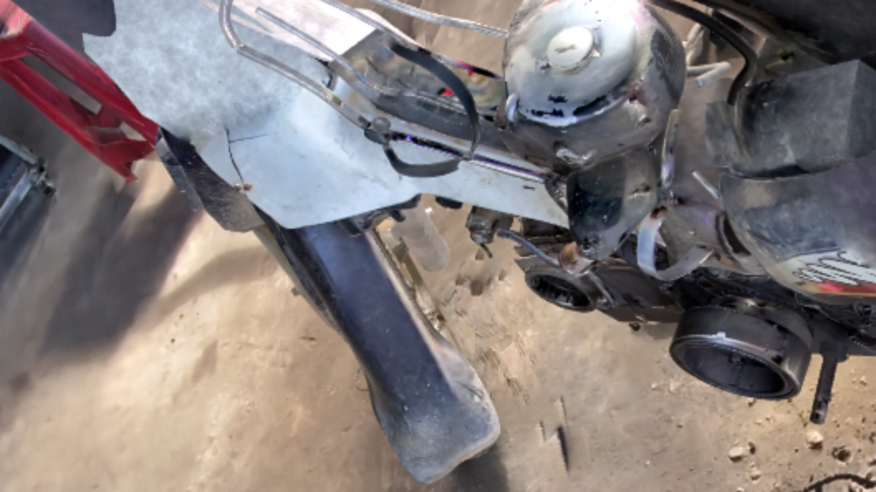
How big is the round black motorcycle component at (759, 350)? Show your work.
Actual size ≈ 10.6 cm
Edge pixels: (677, 323), (807, 366)
Apparent size = √((807 − 677)² + (366 − 323)²) = 137 px
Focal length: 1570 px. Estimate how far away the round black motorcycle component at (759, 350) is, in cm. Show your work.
Depth = focal length × actual size / apparent size = 1570 × 10.6 / 137 = 121.5 cm
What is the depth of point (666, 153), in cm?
114.5
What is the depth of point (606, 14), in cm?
116.8
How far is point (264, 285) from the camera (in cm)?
247.2
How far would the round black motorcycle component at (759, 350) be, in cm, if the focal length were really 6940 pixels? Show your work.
Depth = focal length × actual size / apparent size = 6940 × 10.6 / 137 = 537.0 cm
